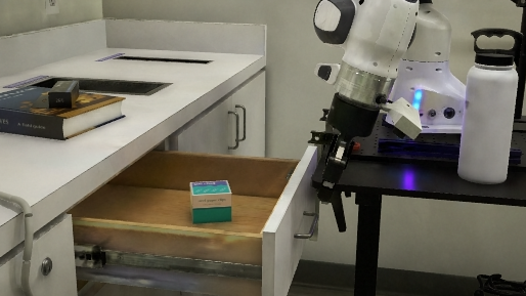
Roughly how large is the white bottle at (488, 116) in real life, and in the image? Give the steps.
True size ≈ 21.6 cm
Edges: (482, 183), (493, 65)
Size in the image = sqrt((493 - 482)^2 + (183 - 65)^2) = 119 px
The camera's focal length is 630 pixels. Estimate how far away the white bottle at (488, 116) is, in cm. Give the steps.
Depth = focal length * true size / size in the image = 630 * 21.6 / 119 = 114.4 cm
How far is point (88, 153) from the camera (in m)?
1.051
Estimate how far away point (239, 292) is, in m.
0.952
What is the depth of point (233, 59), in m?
2.062
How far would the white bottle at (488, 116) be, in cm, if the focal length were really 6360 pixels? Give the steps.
Depth = focal length * true size / size in the image = 6360 * 21.6 / 119 = 1154.4 cm
